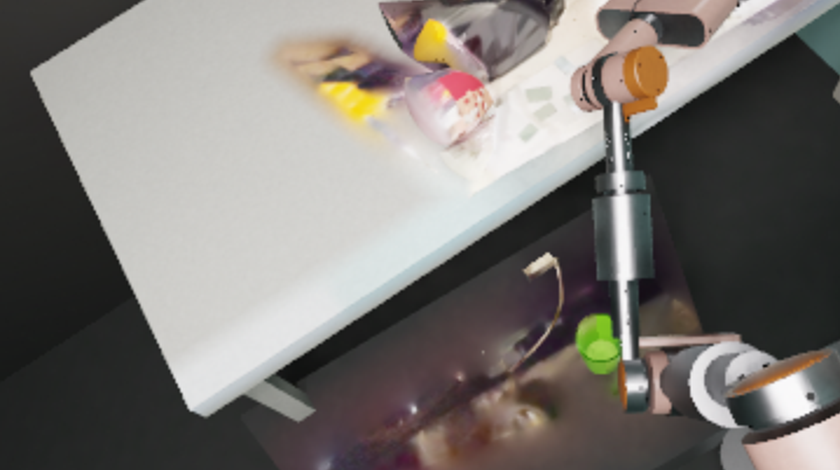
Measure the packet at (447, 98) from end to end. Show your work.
Actual size ≈ 10.9 cm
Edges: (414, 123), (475, 77)
Size in pixels = √((475 - 414)² + (123 - 77)²) = 76 px
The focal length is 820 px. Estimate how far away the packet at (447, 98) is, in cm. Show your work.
Distance from the camera = focal length × actual size / size in pixels = 820 × 10.9 / 76 = 117.6 cm
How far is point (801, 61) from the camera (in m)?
1.946
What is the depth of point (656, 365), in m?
0.855
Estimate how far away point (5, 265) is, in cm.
172.5
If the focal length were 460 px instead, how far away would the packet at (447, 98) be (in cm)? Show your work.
Distance from the camera = focal length × actual size / size in pixels = 460 × 10.9 / 76 = 66.0 cm
